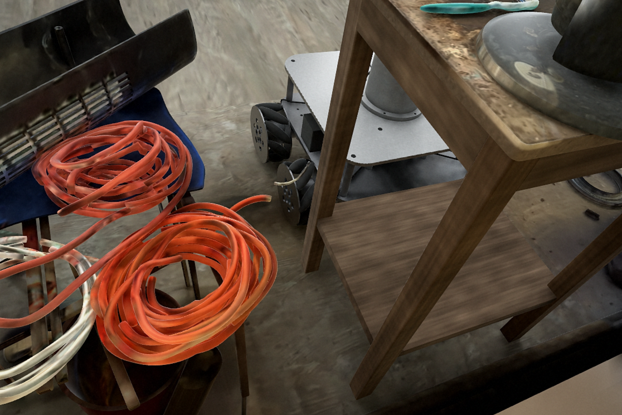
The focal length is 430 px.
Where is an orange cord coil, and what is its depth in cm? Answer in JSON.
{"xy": [237, 274], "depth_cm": 43.2}
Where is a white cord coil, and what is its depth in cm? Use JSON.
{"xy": [6, 394], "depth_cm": 33.2}
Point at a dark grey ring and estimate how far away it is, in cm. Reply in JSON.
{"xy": [611, 201], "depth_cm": 151.5}
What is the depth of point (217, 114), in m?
1.51
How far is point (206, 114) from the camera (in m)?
1.50
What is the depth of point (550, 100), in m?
0.40
